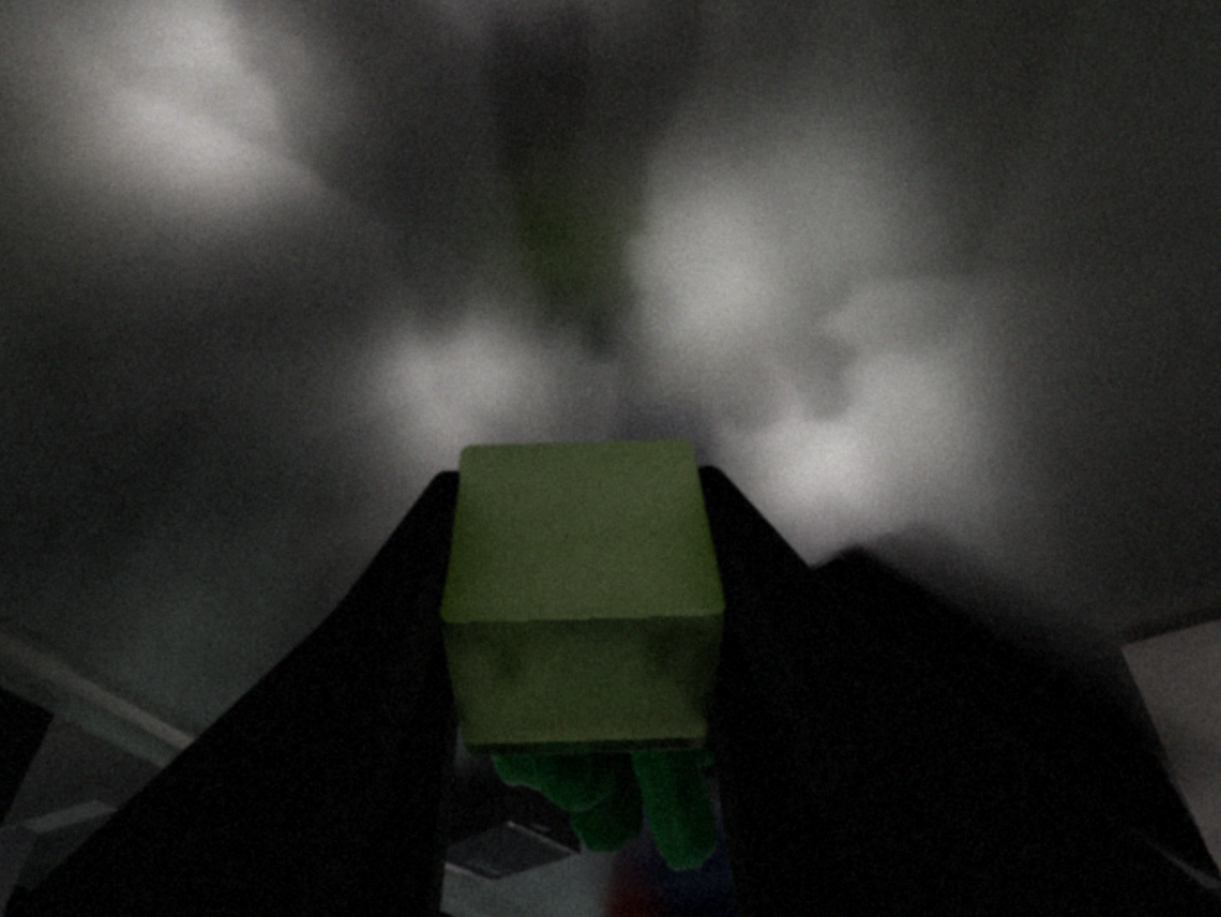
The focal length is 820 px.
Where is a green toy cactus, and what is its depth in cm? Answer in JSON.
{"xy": [595, 634], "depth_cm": 8.9}
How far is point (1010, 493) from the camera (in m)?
0.169
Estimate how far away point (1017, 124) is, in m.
0.117
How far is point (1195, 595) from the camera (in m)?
0.193
